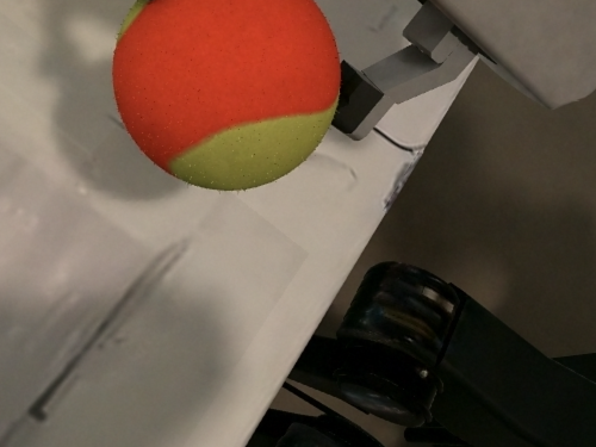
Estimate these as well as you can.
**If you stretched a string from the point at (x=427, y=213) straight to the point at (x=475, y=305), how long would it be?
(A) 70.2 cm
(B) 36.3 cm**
A

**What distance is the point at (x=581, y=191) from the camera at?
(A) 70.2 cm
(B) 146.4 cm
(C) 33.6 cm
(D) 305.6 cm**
B

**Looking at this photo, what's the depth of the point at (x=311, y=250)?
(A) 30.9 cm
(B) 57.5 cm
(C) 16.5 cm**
A

